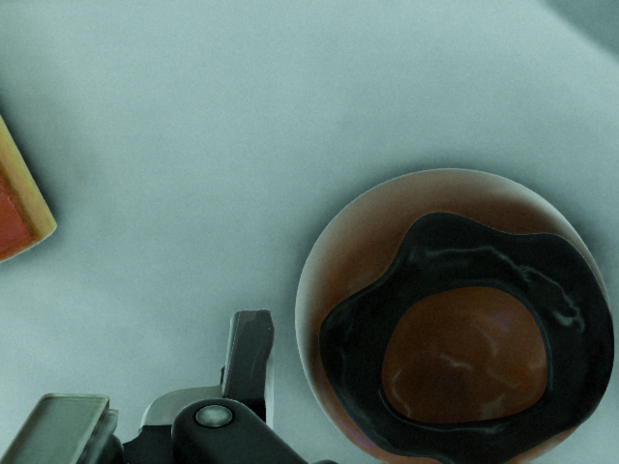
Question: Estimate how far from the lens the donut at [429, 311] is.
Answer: 0.148 m

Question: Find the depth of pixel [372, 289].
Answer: 0.144 m

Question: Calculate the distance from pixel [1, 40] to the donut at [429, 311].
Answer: 0.095 m

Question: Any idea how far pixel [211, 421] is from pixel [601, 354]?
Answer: 0.075 m

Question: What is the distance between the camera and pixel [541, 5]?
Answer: 0.153 m

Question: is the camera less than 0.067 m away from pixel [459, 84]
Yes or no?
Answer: no

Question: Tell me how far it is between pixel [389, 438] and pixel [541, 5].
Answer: 0.086 m

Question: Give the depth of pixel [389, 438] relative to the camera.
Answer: 0.152 m

